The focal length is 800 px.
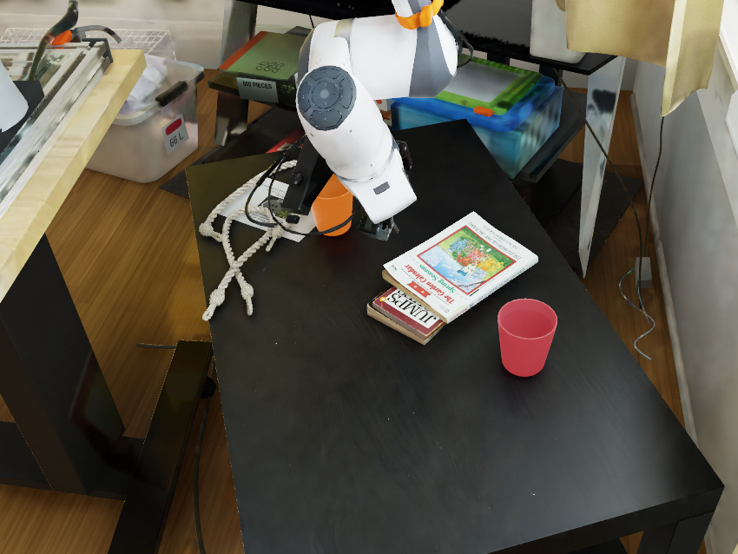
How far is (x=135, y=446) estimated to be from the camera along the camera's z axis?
1480 mm

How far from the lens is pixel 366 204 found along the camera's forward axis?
0.988 meters

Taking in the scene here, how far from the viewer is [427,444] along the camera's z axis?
0.982m

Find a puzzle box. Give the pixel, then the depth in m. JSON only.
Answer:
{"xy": [252, 85], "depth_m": 1.988}

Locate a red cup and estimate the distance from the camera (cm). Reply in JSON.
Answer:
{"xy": [516, 320], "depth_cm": 106.5}

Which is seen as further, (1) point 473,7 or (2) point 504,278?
(1) point 473,7

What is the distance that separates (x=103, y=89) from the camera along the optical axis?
1155 mm

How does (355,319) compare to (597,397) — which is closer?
(597,397)

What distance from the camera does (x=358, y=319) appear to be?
1.159m

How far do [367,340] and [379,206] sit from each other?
0.226 metres

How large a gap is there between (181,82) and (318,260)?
116.2cm

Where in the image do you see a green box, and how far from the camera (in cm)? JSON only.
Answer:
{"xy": [279, 62], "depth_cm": 202.7}

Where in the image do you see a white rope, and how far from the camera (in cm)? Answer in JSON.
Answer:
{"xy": [246, 290], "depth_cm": 118.9}

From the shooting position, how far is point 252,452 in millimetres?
988

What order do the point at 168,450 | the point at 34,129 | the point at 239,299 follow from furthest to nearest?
the point at 168,450 → the point at 239,299 → the point at 34,129

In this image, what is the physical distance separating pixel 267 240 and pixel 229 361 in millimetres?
270

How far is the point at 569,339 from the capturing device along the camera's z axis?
3.622ft

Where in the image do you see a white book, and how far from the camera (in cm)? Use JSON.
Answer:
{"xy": [466, 280], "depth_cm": 115.0}

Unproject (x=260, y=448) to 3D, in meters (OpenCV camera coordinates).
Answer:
(-0.135, 0.213, 0.992)

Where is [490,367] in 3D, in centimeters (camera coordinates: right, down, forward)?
(16.5, 12.3, 107.2)

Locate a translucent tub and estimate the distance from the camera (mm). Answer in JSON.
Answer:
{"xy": [163, 122], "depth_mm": 2231}

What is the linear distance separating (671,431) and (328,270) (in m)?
0.553

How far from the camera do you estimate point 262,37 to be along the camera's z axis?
2142 millimetres
